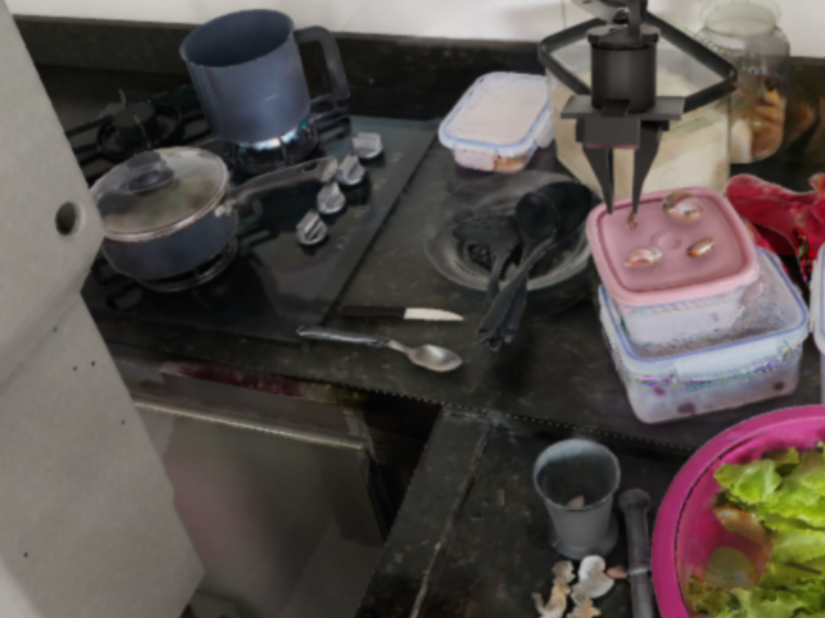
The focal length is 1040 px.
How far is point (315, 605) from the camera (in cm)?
144.3
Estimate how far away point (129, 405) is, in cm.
92.5
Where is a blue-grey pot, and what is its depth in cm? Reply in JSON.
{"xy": [252, 104], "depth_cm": 133.5}
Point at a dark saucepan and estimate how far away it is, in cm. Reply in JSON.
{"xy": [196, 234], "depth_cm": 116.1}
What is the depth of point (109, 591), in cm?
92.6
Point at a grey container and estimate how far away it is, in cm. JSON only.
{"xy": [588, 472], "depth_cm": 92.9}
